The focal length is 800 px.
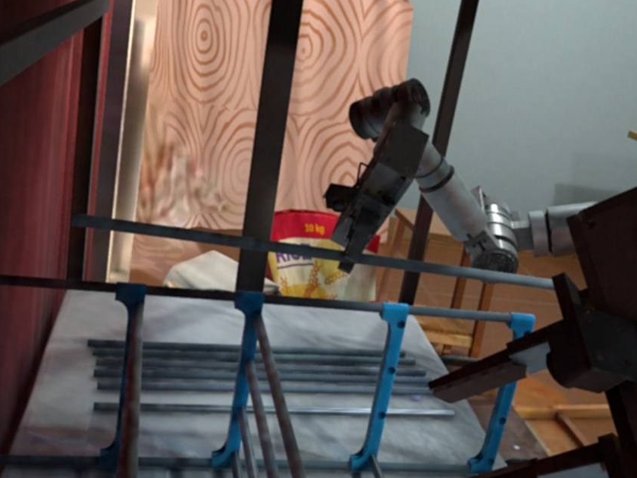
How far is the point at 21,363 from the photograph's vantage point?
1.231 m

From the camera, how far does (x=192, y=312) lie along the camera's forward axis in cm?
151.4

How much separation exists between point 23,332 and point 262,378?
1.229 feet

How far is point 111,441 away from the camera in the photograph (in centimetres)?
109.6

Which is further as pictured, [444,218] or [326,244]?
[326,244]

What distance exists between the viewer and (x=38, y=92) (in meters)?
1.099

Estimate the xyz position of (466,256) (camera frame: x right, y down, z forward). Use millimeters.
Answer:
(462, 53, 2466)

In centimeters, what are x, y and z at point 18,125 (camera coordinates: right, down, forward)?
(-36.6, -13.8, 98.3)

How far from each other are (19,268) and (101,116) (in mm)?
937

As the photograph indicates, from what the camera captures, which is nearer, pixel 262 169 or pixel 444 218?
pixel 444 218

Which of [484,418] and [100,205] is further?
[100,205]

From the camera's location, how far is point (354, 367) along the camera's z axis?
54.58 inches

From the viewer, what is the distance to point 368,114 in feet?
3.545

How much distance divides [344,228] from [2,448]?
608 mm

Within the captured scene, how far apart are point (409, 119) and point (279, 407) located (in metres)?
0.410

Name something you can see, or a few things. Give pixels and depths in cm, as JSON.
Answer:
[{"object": "grey metal rod", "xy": [148, 406], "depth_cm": 117.1}]

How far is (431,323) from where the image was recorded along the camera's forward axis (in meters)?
2.389

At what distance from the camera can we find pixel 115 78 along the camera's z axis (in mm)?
2141
